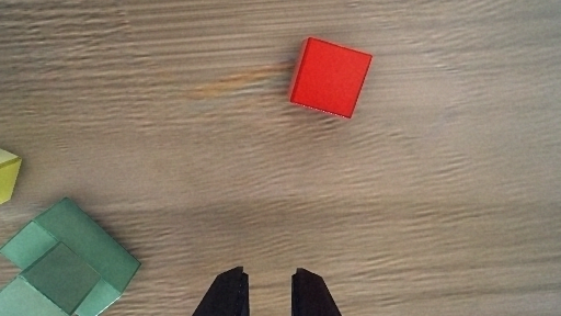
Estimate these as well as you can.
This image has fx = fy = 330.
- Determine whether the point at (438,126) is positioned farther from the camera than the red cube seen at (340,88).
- yes
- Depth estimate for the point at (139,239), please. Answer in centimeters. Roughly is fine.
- 20cm
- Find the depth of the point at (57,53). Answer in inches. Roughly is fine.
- 7in
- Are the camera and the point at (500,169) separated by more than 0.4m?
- no
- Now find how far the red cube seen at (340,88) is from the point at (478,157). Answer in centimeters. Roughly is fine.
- 10cm
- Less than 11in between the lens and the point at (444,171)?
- yes
